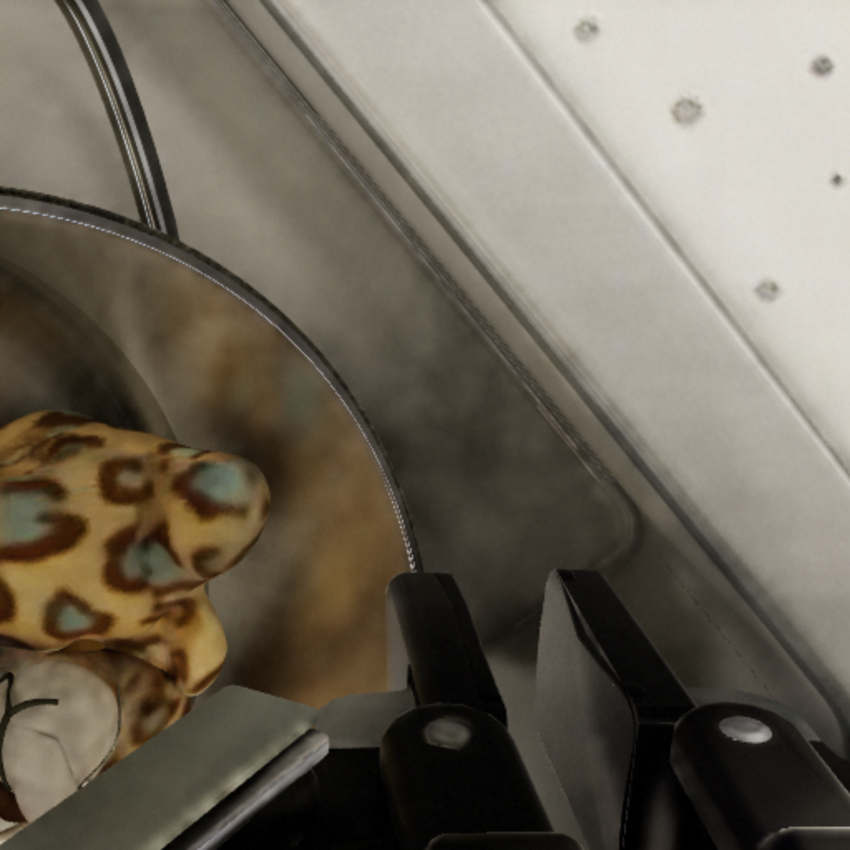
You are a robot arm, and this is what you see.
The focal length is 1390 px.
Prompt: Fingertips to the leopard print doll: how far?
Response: 5 cm

